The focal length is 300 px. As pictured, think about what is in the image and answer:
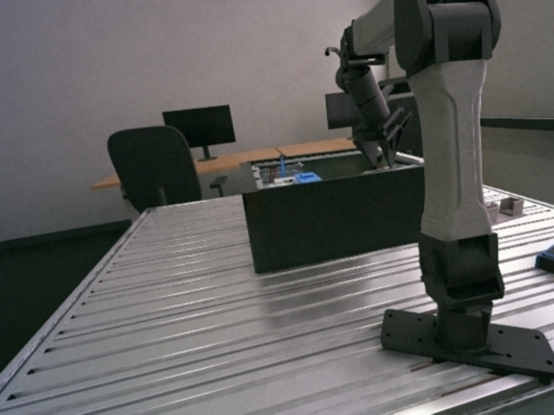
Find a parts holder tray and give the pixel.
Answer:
(506, 213)

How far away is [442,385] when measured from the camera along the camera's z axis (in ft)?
1.057

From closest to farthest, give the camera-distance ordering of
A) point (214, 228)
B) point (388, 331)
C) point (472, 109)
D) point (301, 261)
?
point (472, 109) < point (388, 331) < point (301, 261) < point (214, 228)

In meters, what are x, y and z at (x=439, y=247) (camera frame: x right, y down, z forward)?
(0.191, 0.047, 0.329)

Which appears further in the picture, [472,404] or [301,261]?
[301,261]

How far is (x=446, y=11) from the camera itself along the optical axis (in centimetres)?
28.5

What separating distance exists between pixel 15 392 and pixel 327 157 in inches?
31.00

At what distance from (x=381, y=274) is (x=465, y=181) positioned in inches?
11.32

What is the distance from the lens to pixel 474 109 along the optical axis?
30.1 cm

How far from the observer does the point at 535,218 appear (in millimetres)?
673

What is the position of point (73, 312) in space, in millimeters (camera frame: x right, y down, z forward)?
(-365, 192, 581)

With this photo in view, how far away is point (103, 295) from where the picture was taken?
623mm

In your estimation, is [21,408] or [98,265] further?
[98,265]

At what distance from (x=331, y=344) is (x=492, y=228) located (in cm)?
52.8

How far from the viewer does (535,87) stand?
178.6cm

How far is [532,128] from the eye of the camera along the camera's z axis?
1.756 meters

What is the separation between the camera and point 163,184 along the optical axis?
6.326ft

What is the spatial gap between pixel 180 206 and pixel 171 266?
50.0cm
